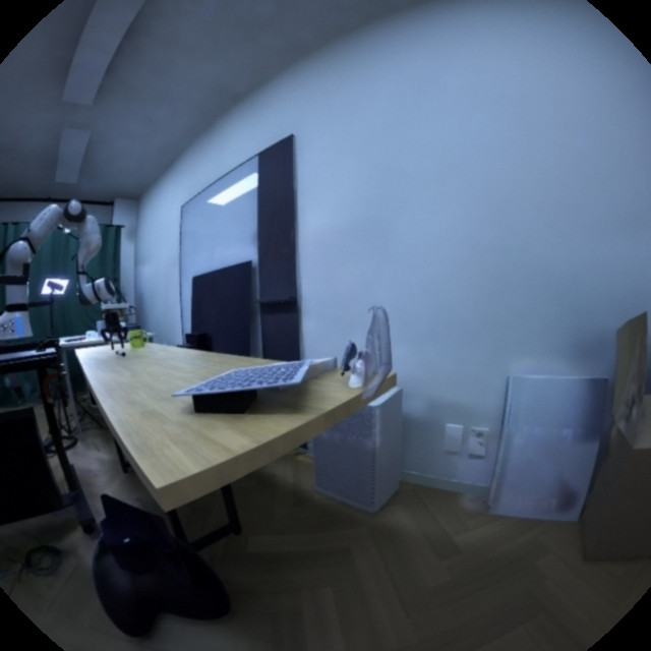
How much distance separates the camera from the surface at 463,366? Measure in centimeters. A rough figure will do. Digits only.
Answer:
104
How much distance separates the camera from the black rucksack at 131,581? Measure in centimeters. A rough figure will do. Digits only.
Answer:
40
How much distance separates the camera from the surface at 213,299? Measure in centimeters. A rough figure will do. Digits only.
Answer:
200
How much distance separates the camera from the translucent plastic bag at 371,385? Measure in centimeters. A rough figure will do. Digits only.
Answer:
46
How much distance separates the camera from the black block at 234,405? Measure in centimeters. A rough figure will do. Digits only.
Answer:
40
